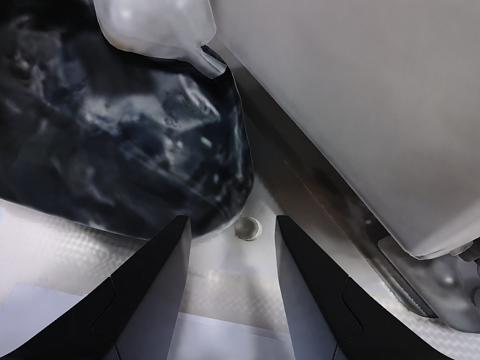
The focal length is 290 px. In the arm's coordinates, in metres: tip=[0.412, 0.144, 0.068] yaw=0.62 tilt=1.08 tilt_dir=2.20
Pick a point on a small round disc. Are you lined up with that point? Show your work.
Small round disc: pixel (250, 230)
Spot straight below the gripper: (236, 271)
Offset right in the image ≈ 0.008 m
Offset up in the image ≈ 0.021 m
Image right, in the arm's axes = (cos(yaw), sin(yaw)) = (cos(0.62), sin(0.62)) = (0.814, 0.581)
Image up, in the arm's axes = (-sin(yaw), cos(yaw)) = (-0.581, 0.814)
Move = offset right × image right + offset up × image up = 0.008 × (0.814, 0.581) + 0.021 × (-0.581, 0.814) = (-0.006, 0.022) m
New position = tip + move = (0.412, 0.144) + (-0.006, 0.022) = (0.406, 0.166) m
Distance to move = √((-0.006)² + 0.022²) = 0.023 m
Lined up (within 0.02 m)? 0.023 ≥ 0.02, so no
